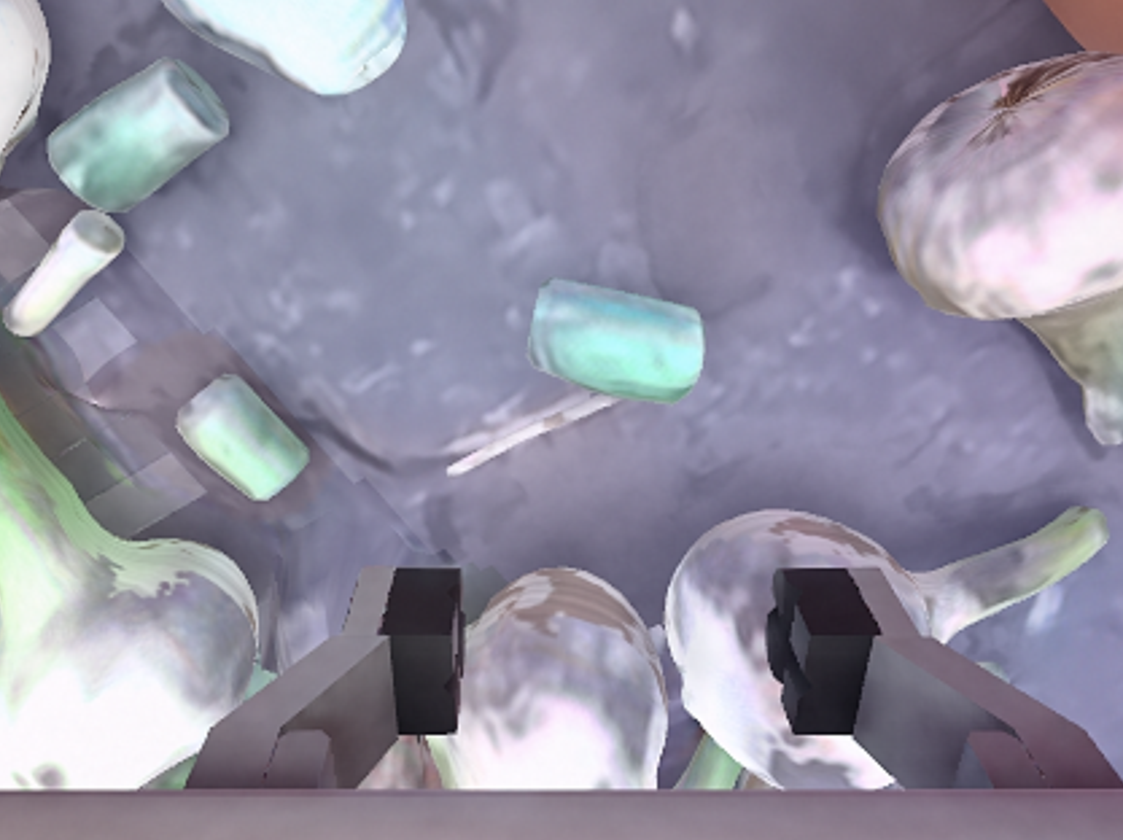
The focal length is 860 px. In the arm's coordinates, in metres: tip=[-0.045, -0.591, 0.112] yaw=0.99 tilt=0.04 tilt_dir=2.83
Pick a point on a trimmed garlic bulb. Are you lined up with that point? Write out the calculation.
Trimmed garlic bulb: pixel (1121, 168)
Going straight down, the gripper lands at: (592, 406)
Offset right in the picture ≈ 0.078 m
Offset up in the picture ≈ 0.061 m
Picture right, in the arm's axes = (cos(yaw), sin(yaw)) = (cos(0.99), sin(0.99)) = (0.549, 0.836)
Picture up, in the arm's axes = (-sin(yaw), cos(yaw)) = (-0.836, 0.549)
Move = offset right × picture right + offset up × picture up = 0.078 × (0.549, 0.836) + 0.061 × (-0.836, 0.549) = (-0.008, 0.099) m
Goal = tip + move = (-0.045, -0.591) + (-0.008, 0.099) = (-0.053, -0.492) m
Length of the move = √((-0.008)² + 0.099²) = 0.099 m
Lined up (within 0.02 m)? 0.099 ≥ 0.02, so no
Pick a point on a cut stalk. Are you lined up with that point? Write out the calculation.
Cut stalk: pixel (152, 135)
Going straight down, the gripper lands at: (592, 406)
Offset right in the picture ≈ -0.086 m
Offset up in the picture ≈ 0.061 m
Picture right, in the arm's axes = (cos(yaw), sin(yaw)) = (cos(0.99), sin(0.99)) = (0.549, 0.836)
Picture up, in the arm's axes = (-sin(yaw), cos(yaw)) = (-0.836, 0.549)
Move = offset right × picture right + offset up × picture up = -0.086 × (0.549, 0.836) + 0.061 × (-0.836, 0.549) = (-0.098, -0.038) m
Goal = tip + move = (-0.045, -0.591) + (-0.098, -0.038) = (-0.143, -0.629) m
Length of the move = √((-0.098)² + (-0.038)²) = 0.105 m
Lined up (within 0.02 m)? 0.105 ≥ 0.02, so no
